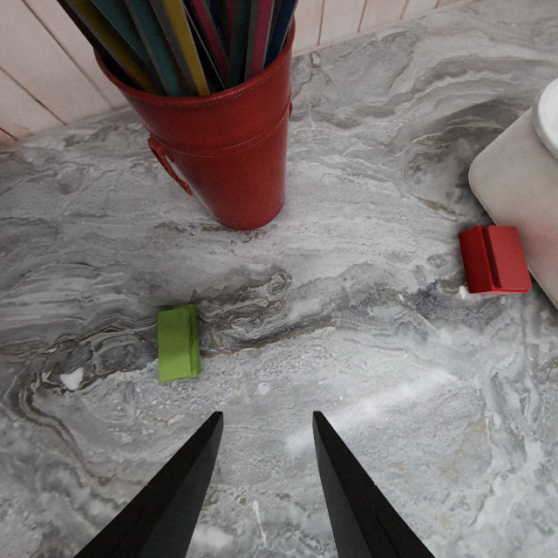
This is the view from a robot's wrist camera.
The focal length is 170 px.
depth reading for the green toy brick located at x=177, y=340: 6 inches
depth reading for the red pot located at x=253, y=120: 3 inches
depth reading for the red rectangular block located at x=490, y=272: 6 inches
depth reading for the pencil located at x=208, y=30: 3 inches
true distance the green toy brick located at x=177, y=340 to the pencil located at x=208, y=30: 8 inches
